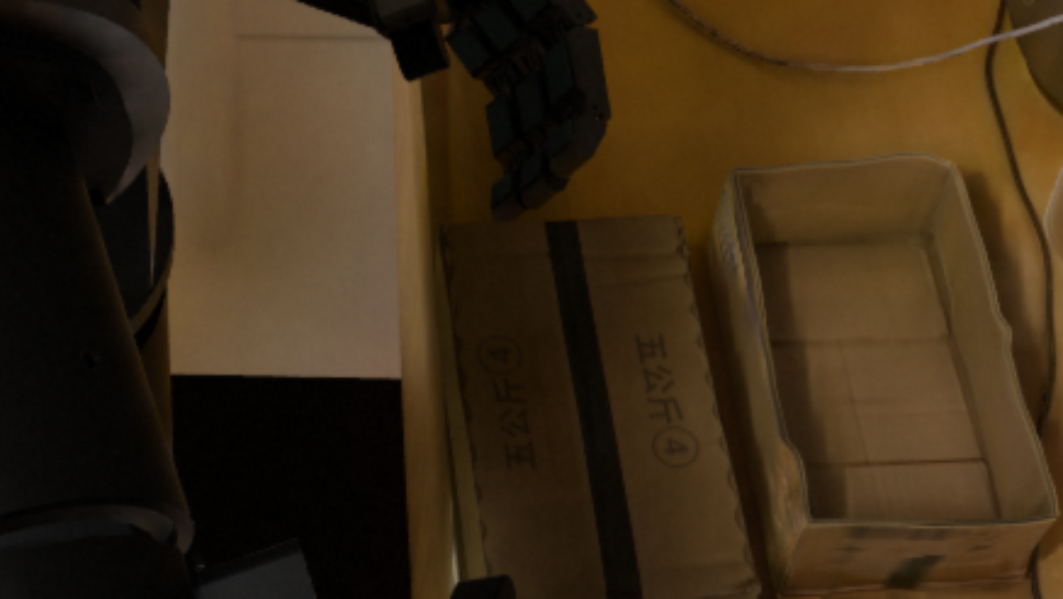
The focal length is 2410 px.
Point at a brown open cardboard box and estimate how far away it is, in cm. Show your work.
Location: (884, 393)
Edge pixels: (837, 160), (925, 591)
Size in pixels = sqrt((925 - 837)^2 + (591 - 160)^2) = 440 px
Physical size: about 24.1 cm
Depth = focal length * physical size / size in pixels = 2410 * 24.1 / 440 = 132.0 cm
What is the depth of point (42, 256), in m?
0.64
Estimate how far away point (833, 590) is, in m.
1.25
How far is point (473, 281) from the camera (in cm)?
126.5
